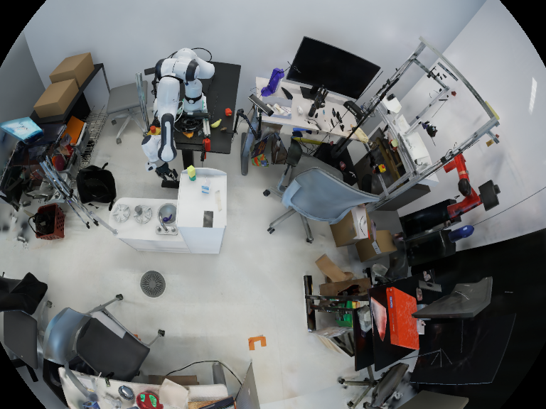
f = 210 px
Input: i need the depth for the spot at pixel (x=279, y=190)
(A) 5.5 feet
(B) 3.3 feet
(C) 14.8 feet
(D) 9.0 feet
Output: (A) 5.5 feet
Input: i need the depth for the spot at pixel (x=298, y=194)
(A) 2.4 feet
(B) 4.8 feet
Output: (B) 4.8 feet
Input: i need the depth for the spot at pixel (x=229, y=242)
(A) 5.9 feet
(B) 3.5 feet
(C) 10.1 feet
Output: (A) 5.9 feet
